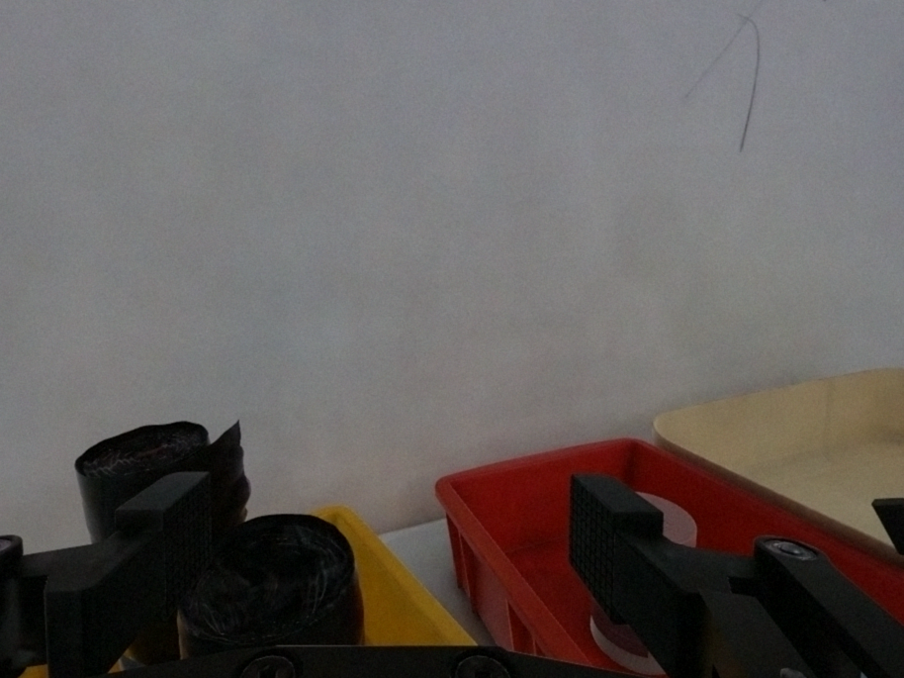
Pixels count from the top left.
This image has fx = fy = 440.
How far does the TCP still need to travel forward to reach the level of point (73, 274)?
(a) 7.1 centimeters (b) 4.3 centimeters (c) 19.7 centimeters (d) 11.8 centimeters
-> (c) 19.7 centimeters
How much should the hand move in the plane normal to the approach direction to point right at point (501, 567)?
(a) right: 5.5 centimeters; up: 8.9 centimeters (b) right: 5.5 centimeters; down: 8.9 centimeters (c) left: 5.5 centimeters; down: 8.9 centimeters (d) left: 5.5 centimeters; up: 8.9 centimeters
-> (b) right: 5.5 centimeters; down: 8.9 centimeters
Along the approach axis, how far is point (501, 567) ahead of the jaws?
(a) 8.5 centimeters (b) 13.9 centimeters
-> (b) 13.9 centimeters
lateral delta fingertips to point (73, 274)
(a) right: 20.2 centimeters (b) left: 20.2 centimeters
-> (b) left: 20.2 centimeters
